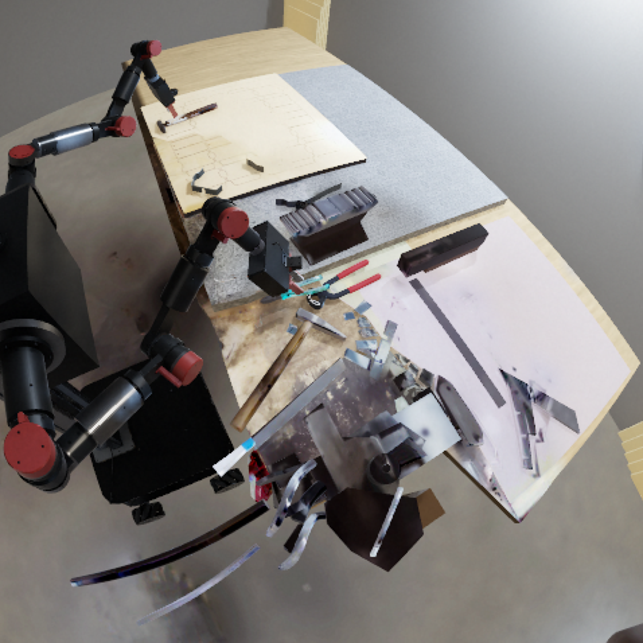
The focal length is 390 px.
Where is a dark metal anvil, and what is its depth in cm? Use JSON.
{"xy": [323, 241], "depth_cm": 99.5}
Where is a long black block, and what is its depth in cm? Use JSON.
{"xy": [429, 261], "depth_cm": 96.8}
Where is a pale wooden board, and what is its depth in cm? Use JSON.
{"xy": [297, 143], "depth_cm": 121.7}
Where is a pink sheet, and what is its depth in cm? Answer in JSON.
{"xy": [501, 316], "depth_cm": 98.1}
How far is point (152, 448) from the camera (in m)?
1.412
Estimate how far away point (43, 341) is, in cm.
52.8
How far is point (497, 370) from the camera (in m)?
0.900
